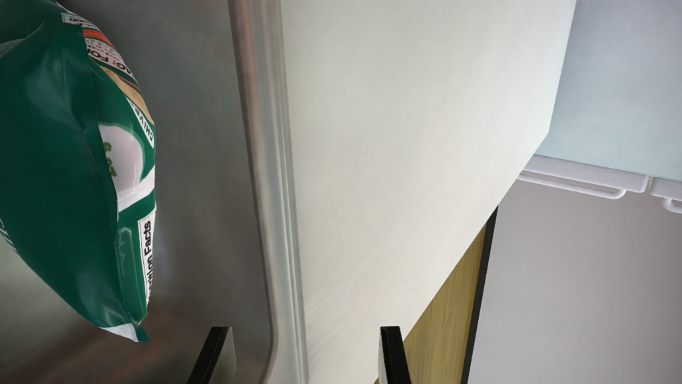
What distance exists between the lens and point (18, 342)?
25.0 centimetres

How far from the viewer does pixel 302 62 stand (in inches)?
9.11

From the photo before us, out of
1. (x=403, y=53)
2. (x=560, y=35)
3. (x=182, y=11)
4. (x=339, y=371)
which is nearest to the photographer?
(x=182, y=11)

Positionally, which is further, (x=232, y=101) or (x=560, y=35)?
(x=560, y=35)

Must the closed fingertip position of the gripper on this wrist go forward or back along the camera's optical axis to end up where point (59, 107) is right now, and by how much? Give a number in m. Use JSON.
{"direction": "back", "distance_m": 0.027}

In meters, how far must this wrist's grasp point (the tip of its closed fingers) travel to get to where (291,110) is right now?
0.13

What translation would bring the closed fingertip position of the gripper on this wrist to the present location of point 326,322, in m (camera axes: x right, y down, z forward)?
(0.001, 0.049, 0.175)

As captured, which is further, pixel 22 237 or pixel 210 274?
pixel 210 274

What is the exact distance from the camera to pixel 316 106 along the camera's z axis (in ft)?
0.83

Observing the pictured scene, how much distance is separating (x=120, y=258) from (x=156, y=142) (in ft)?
0.38

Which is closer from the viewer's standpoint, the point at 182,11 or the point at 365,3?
the point at 182,11

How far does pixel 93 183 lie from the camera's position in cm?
14.3

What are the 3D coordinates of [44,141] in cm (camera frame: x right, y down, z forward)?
(-9.7, -1.6, 13.4)

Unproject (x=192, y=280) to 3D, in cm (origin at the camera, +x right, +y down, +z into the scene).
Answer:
(-10.9, 6.5, 30.2)

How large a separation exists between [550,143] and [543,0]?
2.018ft

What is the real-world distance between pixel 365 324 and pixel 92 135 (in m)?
0.32

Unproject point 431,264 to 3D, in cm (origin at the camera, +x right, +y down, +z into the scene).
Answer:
(11.9, 9.4, 53.7)

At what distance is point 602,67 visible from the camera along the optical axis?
109.4cm

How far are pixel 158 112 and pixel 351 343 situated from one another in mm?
262

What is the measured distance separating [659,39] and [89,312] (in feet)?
4.23

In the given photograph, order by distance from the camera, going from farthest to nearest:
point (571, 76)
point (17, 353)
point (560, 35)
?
point (571, 76)
point (560, 35)
point (17, 353)

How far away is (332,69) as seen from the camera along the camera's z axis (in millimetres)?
256

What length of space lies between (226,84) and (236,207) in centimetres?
7.2

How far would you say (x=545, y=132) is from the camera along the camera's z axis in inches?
45.86

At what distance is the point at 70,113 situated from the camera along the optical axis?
0.426ft

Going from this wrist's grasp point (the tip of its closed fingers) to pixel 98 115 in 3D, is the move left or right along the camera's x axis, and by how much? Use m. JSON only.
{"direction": "left", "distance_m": 0.067}

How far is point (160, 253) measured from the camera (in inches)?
11.70
